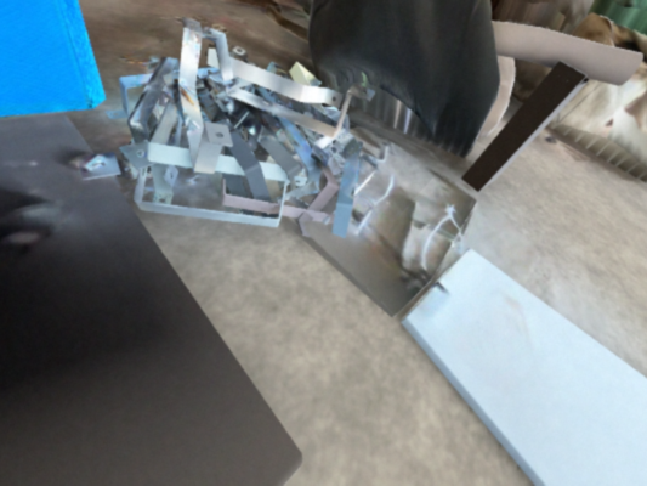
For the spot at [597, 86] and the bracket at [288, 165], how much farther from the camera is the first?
around 0.435 meters
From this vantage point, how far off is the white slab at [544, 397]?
around 0.313 meters
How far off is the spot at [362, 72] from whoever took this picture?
around 0.477 meters
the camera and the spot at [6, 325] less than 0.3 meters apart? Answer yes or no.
yes
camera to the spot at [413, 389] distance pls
around 0.287 meters
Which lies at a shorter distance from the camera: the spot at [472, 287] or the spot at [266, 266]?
the spot at [266, 266]
